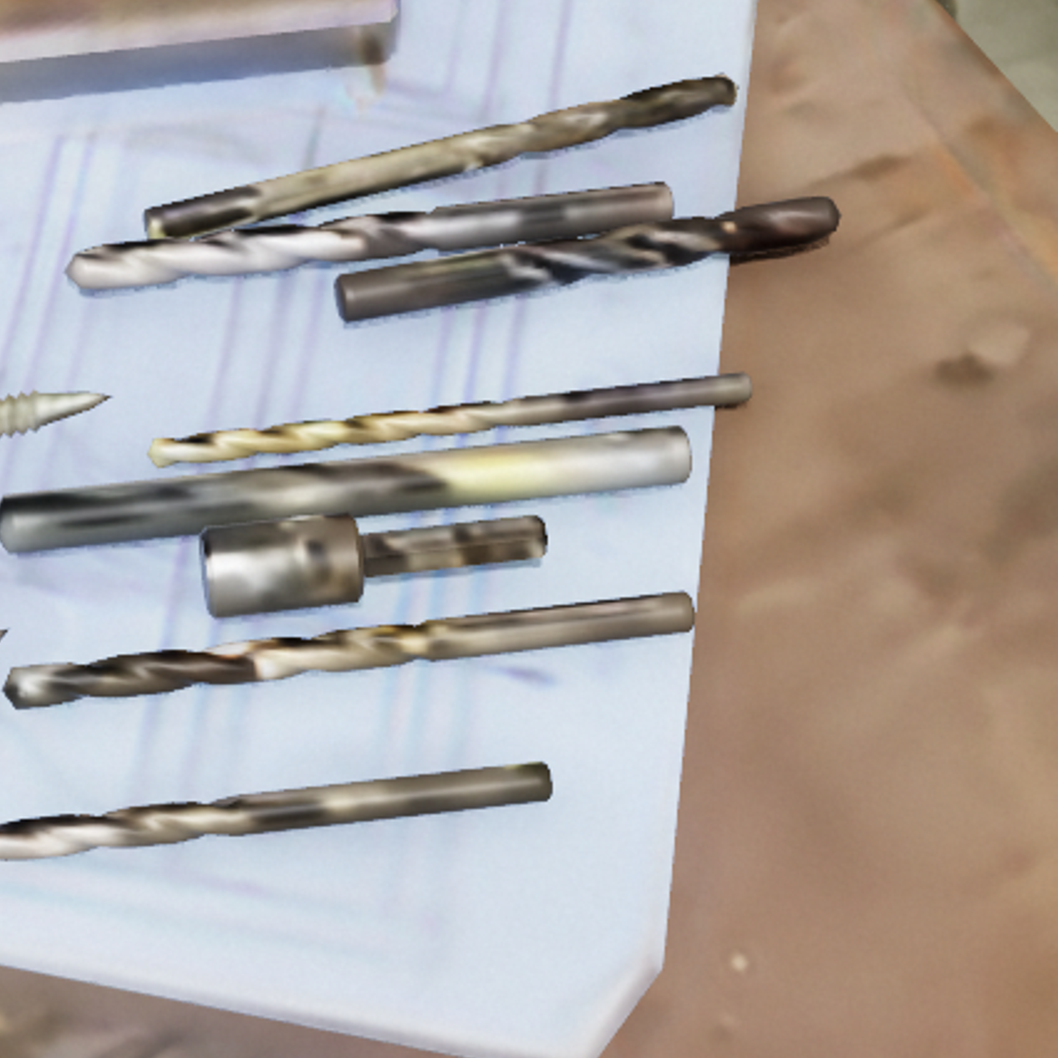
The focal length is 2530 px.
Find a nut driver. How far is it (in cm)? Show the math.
Position in the image: (294, 573)
Edges: (202, 574), (547, 535)
Size in the image = √((547 − 202)² + (574 − 535)²) = 347 px
Actual size ≈ 4.8 cm
Depth = focal length × actual size / size in the image = 2530 × 4.8 / 347 = 35.0 cm
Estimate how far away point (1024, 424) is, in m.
0.369
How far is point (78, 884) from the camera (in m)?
0.327
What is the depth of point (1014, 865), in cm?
33.5
